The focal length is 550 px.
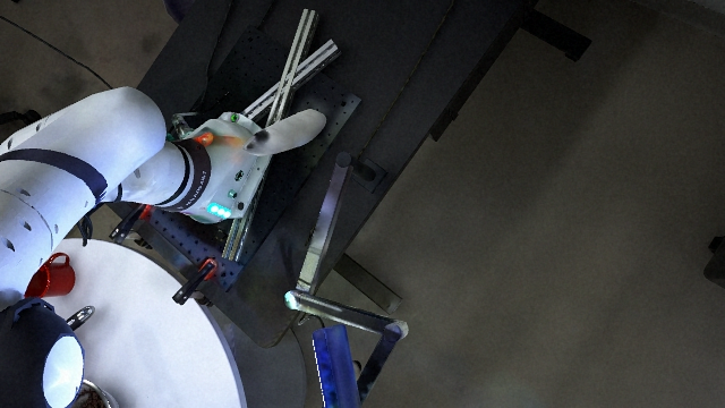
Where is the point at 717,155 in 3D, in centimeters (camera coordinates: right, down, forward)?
(102.5, -13.9, 157.5)

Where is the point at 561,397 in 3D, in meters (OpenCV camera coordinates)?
(0.589, 0.573, 1.619)

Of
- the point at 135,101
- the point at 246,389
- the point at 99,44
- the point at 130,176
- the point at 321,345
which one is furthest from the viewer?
the point at 99,44

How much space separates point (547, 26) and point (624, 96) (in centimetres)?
31.9

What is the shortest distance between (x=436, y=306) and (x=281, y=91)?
3.186 ft

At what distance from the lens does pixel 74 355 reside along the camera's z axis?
1.739 feet

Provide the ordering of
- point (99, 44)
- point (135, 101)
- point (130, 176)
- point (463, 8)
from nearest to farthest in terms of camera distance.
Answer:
point (135, 101) < point (130, 176) < point (463, 8) < point (99, 44)

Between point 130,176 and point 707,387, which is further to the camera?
point 707,387

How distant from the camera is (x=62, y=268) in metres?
1.249

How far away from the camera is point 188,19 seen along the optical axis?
1185 mm

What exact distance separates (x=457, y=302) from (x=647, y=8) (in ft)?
3.541

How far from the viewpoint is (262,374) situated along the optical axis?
1859mm

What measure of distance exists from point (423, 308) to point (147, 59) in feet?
4.815

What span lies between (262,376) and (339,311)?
1.169 metres

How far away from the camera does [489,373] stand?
1.684 metres

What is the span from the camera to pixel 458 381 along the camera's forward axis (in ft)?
5.603

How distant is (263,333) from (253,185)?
28.4cm

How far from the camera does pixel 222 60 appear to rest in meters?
1.147

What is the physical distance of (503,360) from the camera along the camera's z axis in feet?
5.501

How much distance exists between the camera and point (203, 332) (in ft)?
3.820

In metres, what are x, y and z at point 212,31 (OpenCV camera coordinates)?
(-0.320, -0.368, 1.164)

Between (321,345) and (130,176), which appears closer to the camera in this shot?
(321,345)
